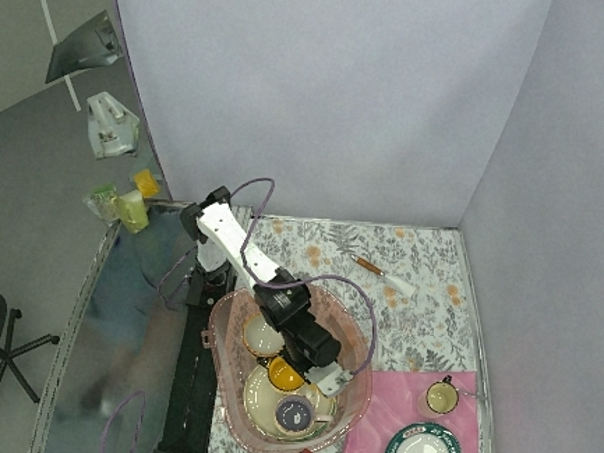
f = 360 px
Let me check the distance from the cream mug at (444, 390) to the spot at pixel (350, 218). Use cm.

around 66.9 cm

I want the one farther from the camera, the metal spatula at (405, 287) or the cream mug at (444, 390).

the metal spatula

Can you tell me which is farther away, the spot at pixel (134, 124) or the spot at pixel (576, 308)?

the spot at pixel (134, 124)

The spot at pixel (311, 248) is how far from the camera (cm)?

around 115.6 cm

